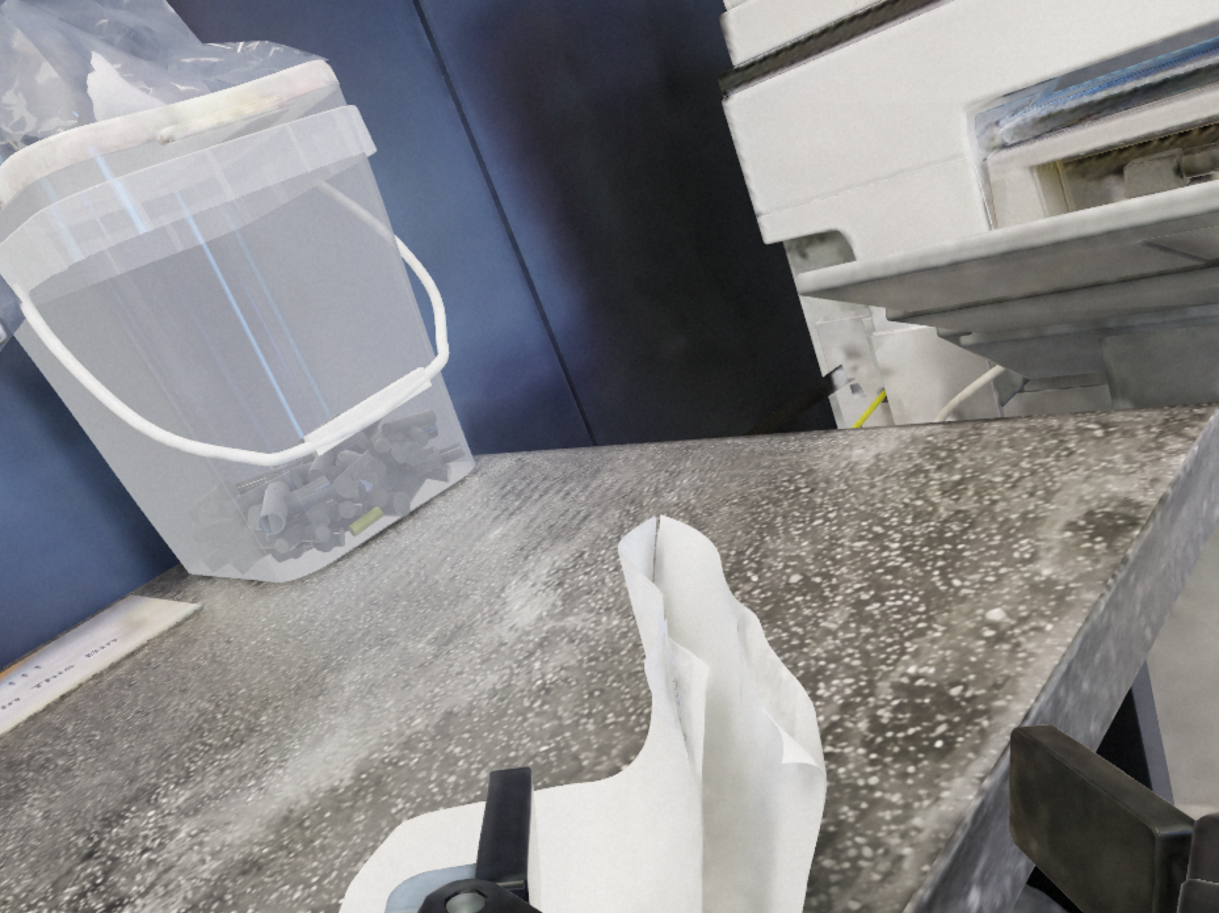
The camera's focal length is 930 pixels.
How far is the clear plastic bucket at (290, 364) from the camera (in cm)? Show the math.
Real size ≈ 23.2 cm
Edges: (151, 141), (334, 561)
Apparent size = √((334 - 151)² + (561 - 141)²) = 458 px
Distance from the camera = focal length · real size / apparent size = 930 · 23.2 / 458 = 47.1 cm
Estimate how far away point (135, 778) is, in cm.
38.0
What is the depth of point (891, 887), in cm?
19.0
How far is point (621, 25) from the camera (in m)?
0.98
